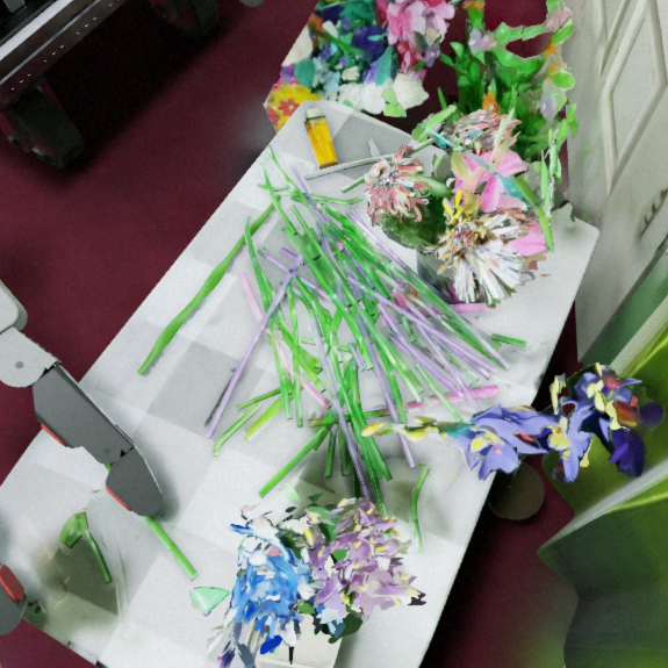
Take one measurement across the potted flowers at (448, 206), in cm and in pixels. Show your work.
Actual span ≈ 17.4 cm
Endpoints: (365, 208), (570, 204)
Span in pixels = √((570 − 365)² + (208 − 204)²) = 205 px
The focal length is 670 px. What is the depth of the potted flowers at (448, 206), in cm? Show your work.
Distance = focal length × actual span ÷ span in pixels = 670 × 17.4 ÷ 205 = 56.9 cm
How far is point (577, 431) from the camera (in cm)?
57.4
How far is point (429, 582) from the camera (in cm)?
58.0
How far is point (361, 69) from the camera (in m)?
0.95
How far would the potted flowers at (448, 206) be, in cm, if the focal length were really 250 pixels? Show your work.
Distance = focal length × actual span ÷ span in pixels = 250 × 17.4 ÷ 205 = 21.2 cm
